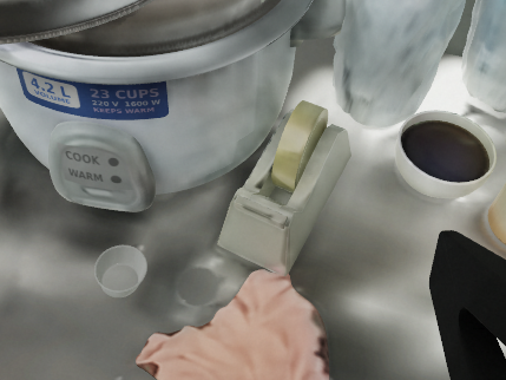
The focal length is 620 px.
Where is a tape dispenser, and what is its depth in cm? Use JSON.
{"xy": [317, 161], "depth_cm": 64.4}
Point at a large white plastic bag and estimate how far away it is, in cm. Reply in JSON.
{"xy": [406, 17], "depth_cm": 62.4}
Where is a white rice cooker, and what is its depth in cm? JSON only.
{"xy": [158, 100], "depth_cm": 53.9}
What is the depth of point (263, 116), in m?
0.641
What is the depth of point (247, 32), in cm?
53.2
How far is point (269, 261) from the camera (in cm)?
62.2
